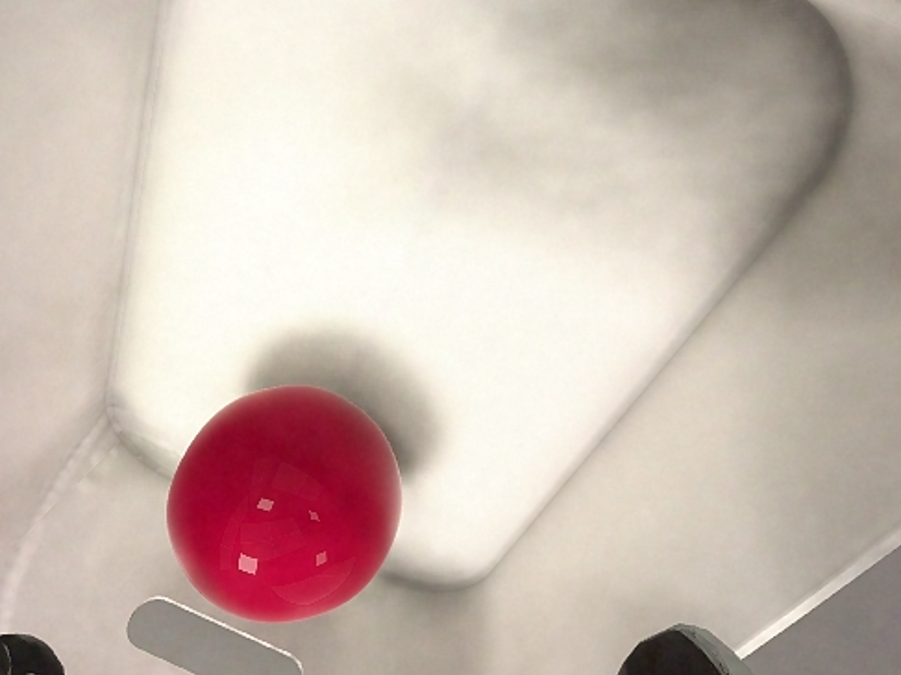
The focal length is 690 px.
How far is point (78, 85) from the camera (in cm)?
17.5
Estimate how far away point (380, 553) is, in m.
0.221
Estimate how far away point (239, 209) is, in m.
0.221
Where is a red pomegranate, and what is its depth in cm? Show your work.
Pixel: (246, 494)
Endpoints: (218, 606), (353, 404)
Span in the image = √((353 - 218)² + (606 - 404)²) = 243 px
Real span ≈ 7.5 cm
Distance = focal length · real span / span in the image = 690 · 7.5 / 243 = 21.3 cm
